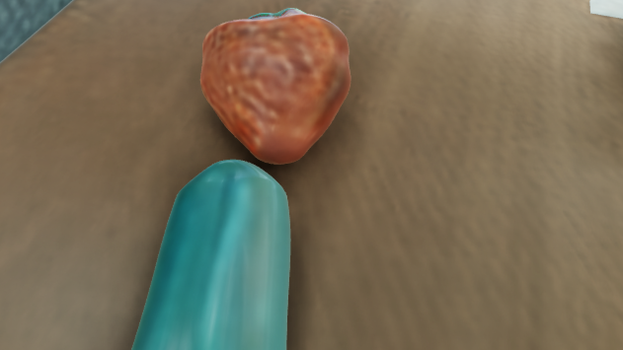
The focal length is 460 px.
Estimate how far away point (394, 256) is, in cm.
11.7
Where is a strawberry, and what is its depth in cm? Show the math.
Location: (266, 107)
Endpoints: (224, 125), (329, 20)
Size in the image = √((329 - 224)² + (125 - 20)²) = 148 px
True size ≈ 3.8 cm
Depth = focal length · true size / size in the image = 460 · 3.8 / 148 = 11.8 cm
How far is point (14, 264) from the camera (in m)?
0.110
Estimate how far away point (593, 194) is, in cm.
13.3
